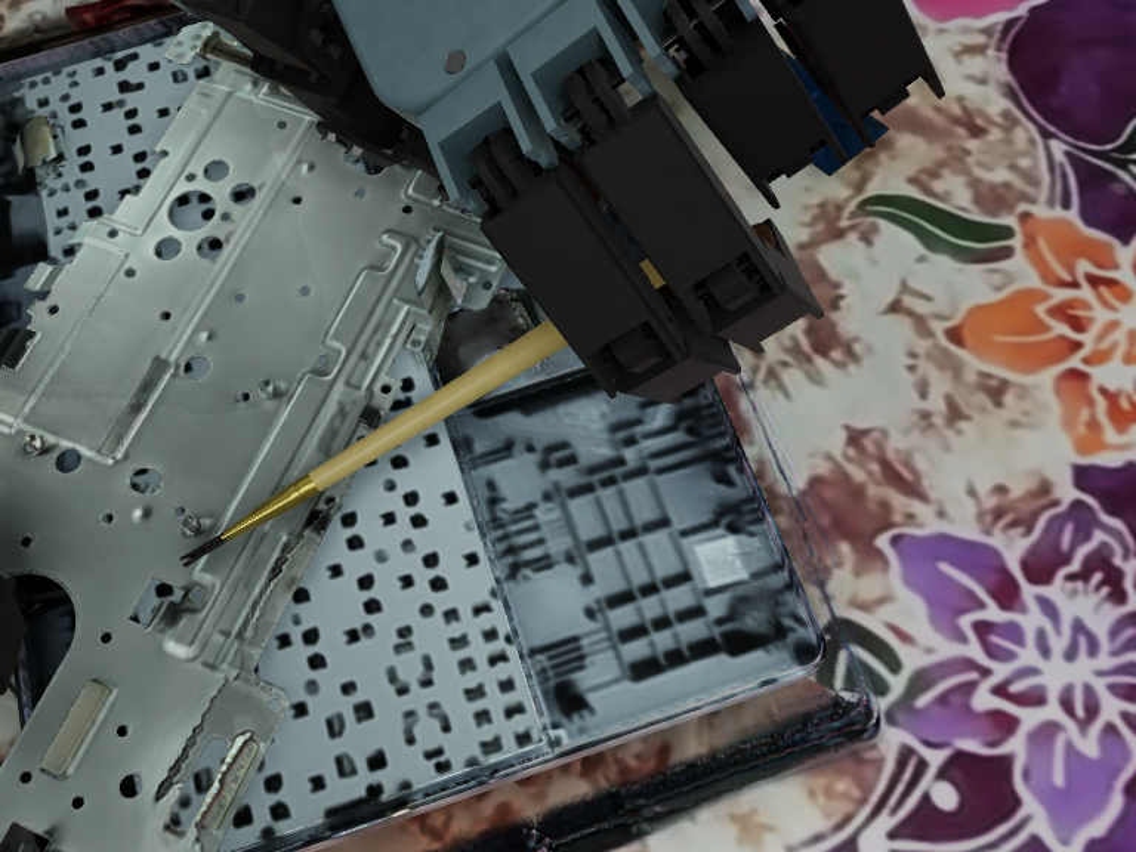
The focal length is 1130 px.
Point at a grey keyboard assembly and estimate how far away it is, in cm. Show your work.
Pixel: (484, 620)
Edge pixels: (256, 675), (764, 497)
Apparent span = sqrt((764 - 256)**2 + (675 - 497)**2) = 538 px
Actual span ~ 15.5 cm
Distance from the camera = focal length * actual span / apparent span = 1130 * 15.5 / 538 = 32.6 cm
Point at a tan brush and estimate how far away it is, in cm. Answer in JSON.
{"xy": [422, 411], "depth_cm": 33.8}
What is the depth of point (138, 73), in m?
0.411
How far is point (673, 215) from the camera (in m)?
0.242
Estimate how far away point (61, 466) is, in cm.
35.4
